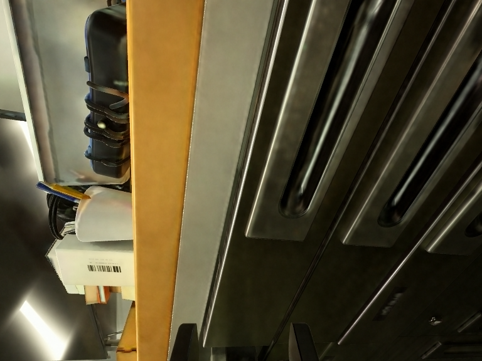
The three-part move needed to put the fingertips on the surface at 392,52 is 8.5 centimeters to the right, 12.1 centimeters up and 7.5 centimeters forward.
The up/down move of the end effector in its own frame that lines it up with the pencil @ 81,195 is 1.7 centimeters down.
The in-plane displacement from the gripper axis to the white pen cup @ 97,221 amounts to 18.2 centimeters to the left and 4.9 centimeters down.
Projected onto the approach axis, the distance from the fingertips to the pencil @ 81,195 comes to 19.2 centimeters.
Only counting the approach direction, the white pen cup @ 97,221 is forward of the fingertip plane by 18.2 centimeters.
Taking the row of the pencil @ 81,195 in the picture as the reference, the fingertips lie below it.
